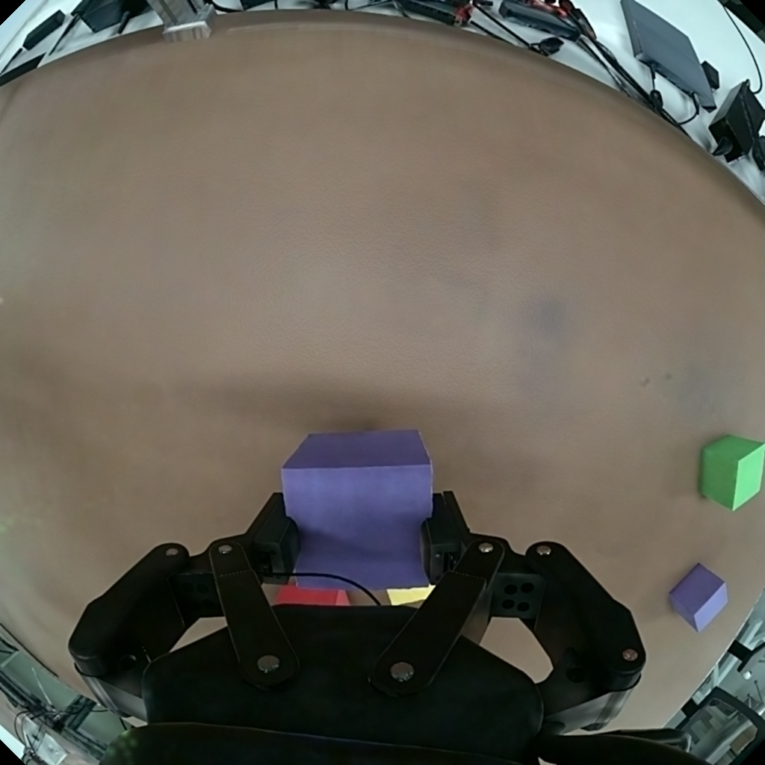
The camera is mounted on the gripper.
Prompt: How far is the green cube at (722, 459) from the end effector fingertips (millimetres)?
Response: 384 mm

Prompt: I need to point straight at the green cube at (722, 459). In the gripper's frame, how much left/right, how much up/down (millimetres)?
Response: 374 mm right / 30 mm down

